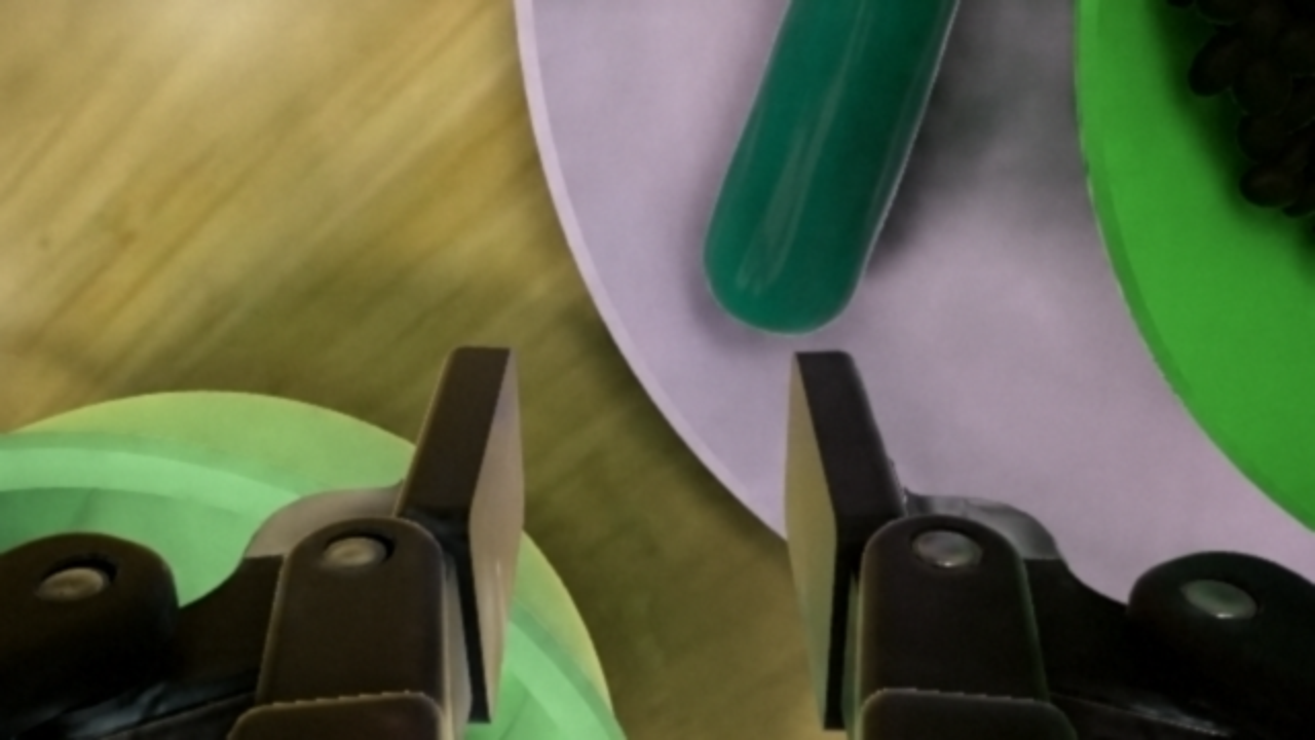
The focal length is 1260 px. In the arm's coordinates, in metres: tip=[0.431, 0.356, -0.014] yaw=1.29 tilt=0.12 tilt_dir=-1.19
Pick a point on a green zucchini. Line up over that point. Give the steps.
Green zucchini: at (874, 60)
Where the gripper would land: (695, 202)
Error right in the picture ~ 0.025 m
Error up in the picture ~ 0.029 m
Picture right, in the arm's axes = (cos(yaw), sin(yaw)) = (cos(1.29), sin(1.29)) = (0.277, 0.961)
Picture up, in the arm's axes = (-sin(yaw), cos(yaw)) = (-0.961, 0.277)
Move = error right * picture right + error up * picture up = 0.025 * (0.277, 0.961) + 0.029 * (-0.961, 0.277) = (-0.021, 0.032) m
New position = tip + move = (0.431, 0.356) + (-0.021, 0.032) = (0.410, 0.388) m
Distance to move = sqrt((-0.021)**2 + 0.032**2) = 0.038 m
Lined up before the move (within 0.02 m)? 0.038 >= 0.02, so no
